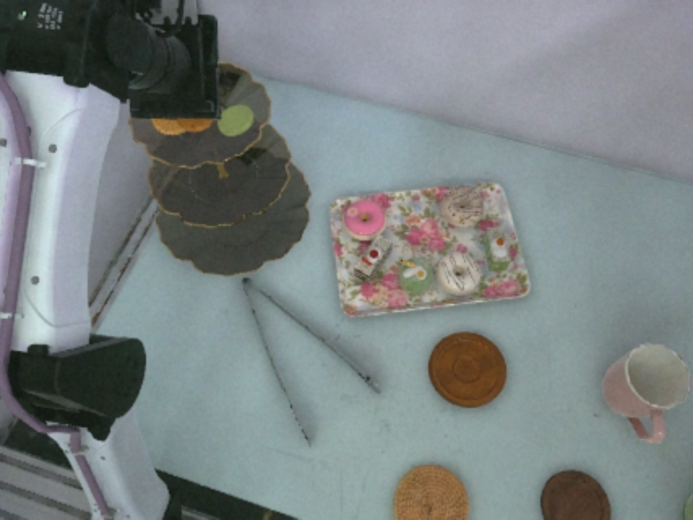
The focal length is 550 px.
Question: Which is nearer to us in this shot, point (8, 249) or the green sweet near (414, 273)?
Answer: point (8, 249)

Question: Compared with point (13, 309), is the reddish brown wooden coaster near (456, 364) closer to the camera?
Answer: nope

Question: Compute the depth of point (575, 56) in camera coordinates. I need it in cm.
Answer: 80.9 cm

Question: Distance of the pink cup near (658, 382) from the lens (cm)?
Answer: 75.0 cm

Question: Which is at less depth: point (327, 475) or point (396, 49)?
Answer: point (327, 475)

Question: dist the pink cup near (658, 382) to the green sweet near (414, 273) (cm)?
Answer: 37.4 cm

Question: Tell me the distance between point (396, 49) and the reddish brown wooden coaster near (456, 364). I need it in cm.
Answer: 52.0 cm

